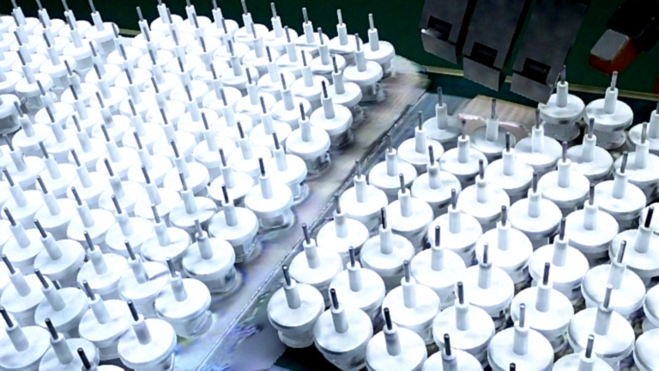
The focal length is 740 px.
**Question:** Please determine how far apart pixel 193,245 and pixel 631,210 are. Use centimetres. Return JSON.
**Answer:** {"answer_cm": 29.6}

**Question:** Please determine how far apart pixel 569,314 and pixel 389,149 are. Use centimetres. Return JSON.
**Answer:** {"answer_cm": 17.4}

**Question:** Please determine how far apart pixel 476,200 and pixel 373,220 are. Use centimetres. Return JSON.
**Answer:** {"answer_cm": 7.3}

**Question:** Pixel 30,91: less than 40 centimeters from camera? Return JSON.
**Answer:** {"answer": false}

**Question:** How far from the camera would you say pixel 569,314 is? Use centimetres. Return JSON.
**Answer:** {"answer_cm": 43.1}

**Question:** Depth reading at pixel 476,200? Use centimetres. Return JSON.
**Answer:** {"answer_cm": 51.4}

**Question:** Let me know the depth of pixel 373,220. Use centimetres. Return JSON.
**Answer:** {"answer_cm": 52.4}

